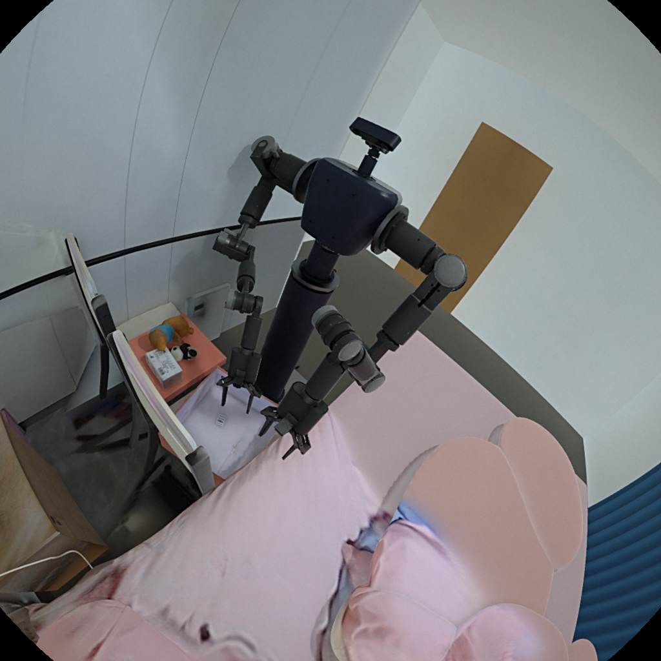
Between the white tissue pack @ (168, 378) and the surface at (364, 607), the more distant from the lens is the white tissue pack @ (168, 378).
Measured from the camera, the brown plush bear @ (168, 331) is 38 in away.
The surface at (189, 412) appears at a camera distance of 36 in.
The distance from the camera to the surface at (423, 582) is 21 in.
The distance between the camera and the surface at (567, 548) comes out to 28 in.
